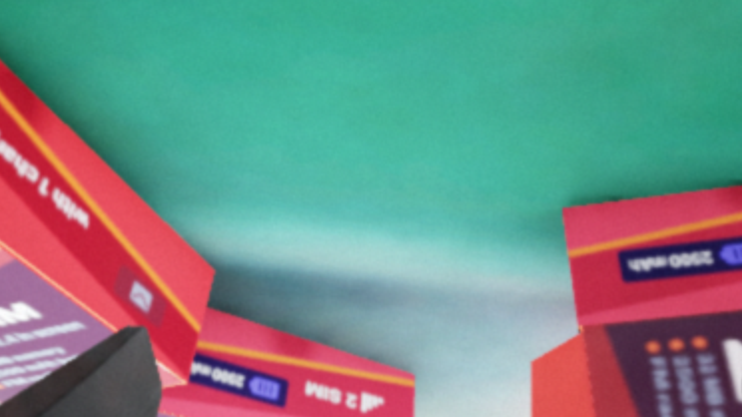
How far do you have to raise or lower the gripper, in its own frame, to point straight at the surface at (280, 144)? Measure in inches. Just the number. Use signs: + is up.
-2.0

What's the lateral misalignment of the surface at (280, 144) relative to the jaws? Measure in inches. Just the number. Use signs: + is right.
-2.4

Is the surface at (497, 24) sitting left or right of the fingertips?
right

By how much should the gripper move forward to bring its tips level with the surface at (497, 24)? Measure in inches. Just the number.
5.5

